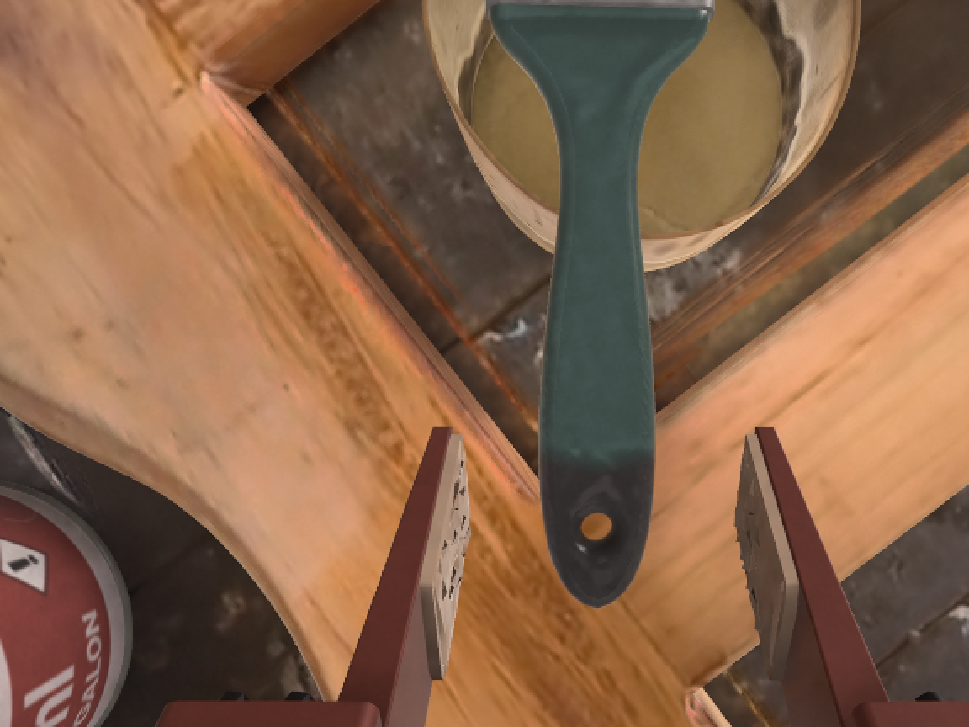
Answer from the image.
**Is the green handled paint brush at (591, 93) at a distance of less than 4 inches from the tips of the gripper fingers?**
Yes.

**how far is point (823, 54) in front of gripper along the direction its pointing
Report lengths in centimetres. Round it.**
Roughly 10 centimetres.

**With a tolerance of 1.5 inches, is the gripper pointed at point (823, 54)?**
No.

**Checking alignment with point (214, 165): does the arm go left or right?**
Left.

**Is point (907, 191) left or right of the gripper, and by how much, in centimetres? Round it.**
11 centimetres right.

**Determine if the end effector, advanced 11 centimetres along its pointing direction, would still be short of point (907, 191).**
Yes.

